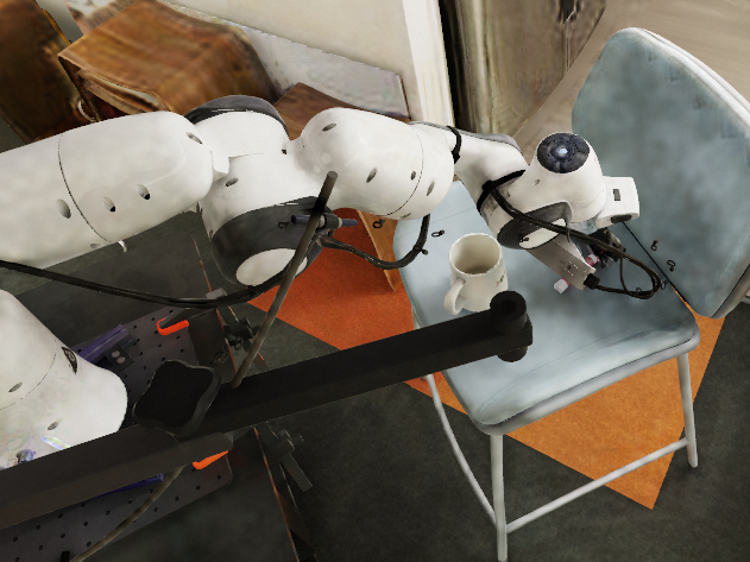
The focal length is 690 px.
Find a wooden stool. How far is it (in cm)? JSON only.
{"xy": [159, 46], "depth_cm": 194.2}
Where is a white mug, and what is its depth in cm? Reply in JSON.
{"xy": [479, 276], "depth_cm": 109.9}
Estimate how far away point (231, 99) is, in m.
0.73
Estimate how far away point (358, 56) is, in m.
1.79
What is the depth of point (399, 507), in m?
1.56
